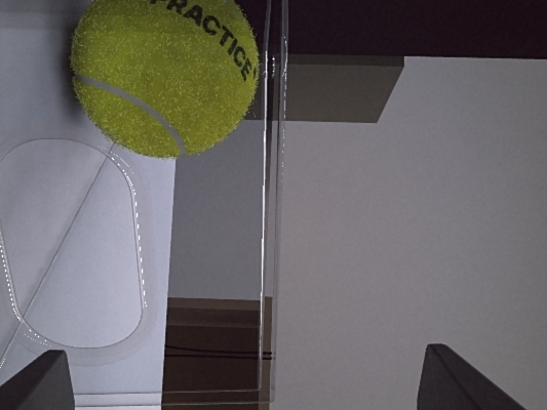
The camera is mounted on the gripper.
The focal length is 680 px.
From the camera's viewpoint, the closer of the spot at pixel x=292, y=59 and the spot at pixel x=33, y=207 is the spot at pixel x=33, y=207.
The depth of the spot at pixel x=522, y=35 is 6 ft.
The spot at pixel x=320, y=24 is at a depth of 6 ft.
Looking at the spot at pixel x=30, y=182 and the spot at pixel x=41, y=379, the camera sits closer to the spot at pixel x=41, y=379.
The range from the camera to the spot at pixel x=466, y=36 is 6 ft.
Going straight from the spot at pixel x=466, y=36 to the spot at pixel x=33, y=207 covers 6 ft.
